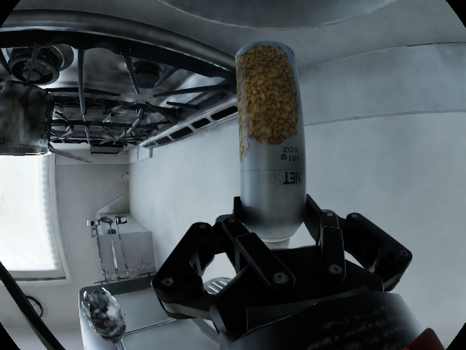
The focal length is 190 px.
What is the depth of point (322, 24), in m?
0.105
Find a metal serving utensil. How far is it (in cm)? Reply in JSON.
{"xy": [103, 308], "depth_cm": 15.2}
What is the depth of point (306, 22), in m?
0.110
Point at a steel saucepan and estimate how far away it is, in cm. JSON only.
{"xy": [29, 113], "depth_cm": 15.2}
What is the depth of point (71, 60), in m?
0.221
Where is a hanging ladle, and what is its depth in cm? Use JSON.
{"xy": [96, 221], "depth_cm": 68.5}
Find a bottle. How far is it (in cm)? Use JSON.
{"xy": [258, 93], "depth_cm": 13.1}
